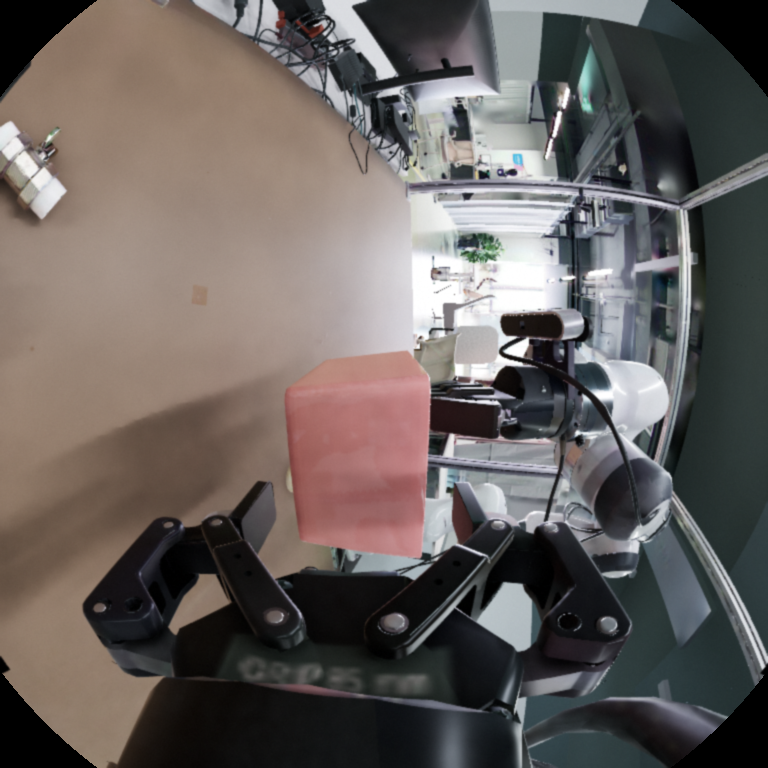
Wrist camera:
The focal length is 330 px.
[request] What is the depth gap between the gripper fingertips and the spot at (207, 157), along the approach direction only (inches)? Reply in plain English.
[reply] The approach-axis offset between the TCP and the spot at (207, 157) is 8.4 in.
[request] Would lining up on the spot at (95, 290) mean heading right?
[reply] no
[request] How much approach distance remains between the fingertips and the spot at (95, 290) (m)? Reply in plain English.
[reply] Looking down the gripper's axis, the fingertips are behind the spot at (95, 290) by 0.087 m.
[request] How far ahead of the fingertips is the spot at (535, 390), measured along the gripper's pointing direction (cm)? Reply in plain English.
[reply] Ignoring sideways offset, the spot at (535, 390) is ahead of the fingertips along the gripper's axis by 12.2 cm.
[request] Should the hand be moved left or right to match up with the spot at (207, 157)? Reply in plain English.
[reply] The lateral correction needed for the spot at (207, 157) is to the left.
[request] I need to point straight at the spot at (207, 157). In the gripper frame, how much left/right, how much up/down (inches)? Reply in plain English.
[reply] To center the spot at (207, 157) on the tool axis, the gripper moves 8.7 in to the left and 12.7 in up.
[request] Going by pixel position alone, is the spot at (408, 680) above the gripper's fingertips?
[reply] No.
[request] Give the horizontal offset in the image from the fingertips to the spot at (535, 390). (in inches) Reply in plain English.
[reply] Centering the tool tip on the spot at (535, 390) calls for a sideways translation of 5.7 in to the right.
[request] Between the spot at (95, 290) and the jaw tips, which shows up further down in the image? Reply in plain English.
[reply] The jaw tips are further down in the image.
